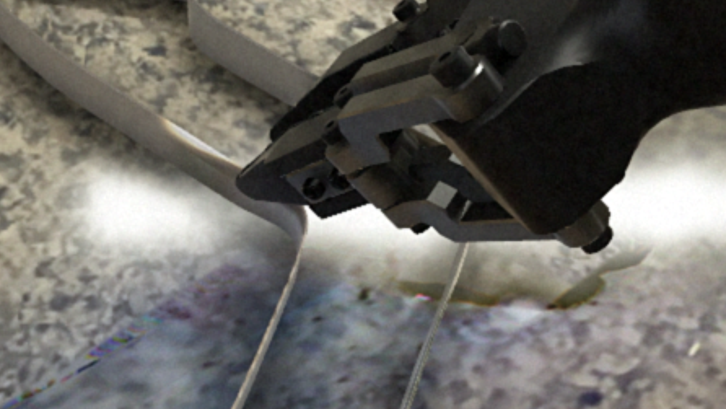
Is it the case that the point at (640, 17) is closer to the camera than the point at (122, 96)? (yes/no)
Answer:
yes
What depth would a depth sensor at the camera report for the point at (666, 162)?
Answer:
Its depth is about 311 millimeters.
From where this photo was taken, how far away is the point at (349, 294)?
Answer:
I'd estimate 257 millimeters.
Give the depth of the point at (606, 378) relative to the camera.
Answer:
Estimated at 257 millimeters.
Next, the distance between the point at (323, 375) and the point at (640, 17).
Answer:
It comes to 146 millimeters.
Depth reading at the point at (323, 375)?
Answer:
About 242 millimeters from the camera.
